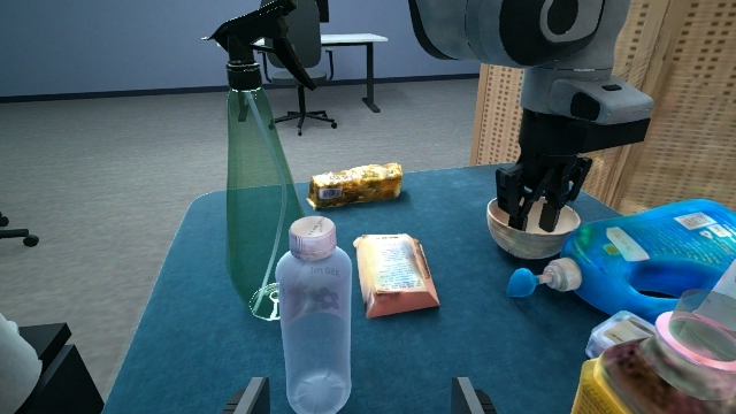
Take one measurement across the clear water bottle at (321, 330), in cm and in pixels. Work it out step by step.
Physical size: about 5.2 cm
Endpoints: (281, 330), (350, 330)
Apparent size = 350 - 281 = 69 px
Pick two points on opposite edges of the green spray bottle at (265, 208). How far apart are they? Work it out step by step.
Physical size: about 23.0 cm
Endpoints: (264, 319), (267, 96)
Apparent size = sqrt((267 - 264)^2 + (319 - 96)^2) = 223 px
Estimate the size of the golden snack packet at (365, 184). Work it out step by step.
Physical size: about 16.3 cm
Endpoints: (309, 192), (401, 179)
Apparent size = sqrt((401 - 309)^2 + (192 - 179)^2) = 93 px
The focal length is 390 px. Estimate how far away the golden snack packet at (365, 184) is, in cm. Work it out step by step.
Depth = focal length * physical size / apparent size = 390 * 16.3 / 93 = 68.4 cm
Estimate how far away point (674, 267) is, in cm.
41.6
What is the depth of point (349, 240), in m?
0.57
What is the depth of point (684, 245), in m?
0.42
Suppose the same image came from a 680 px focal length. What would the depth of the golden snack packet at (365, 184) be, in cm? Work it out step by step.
Depth = focal length * physical size / apparent size = 680 * 16.3 / 93 = 119.2 cm
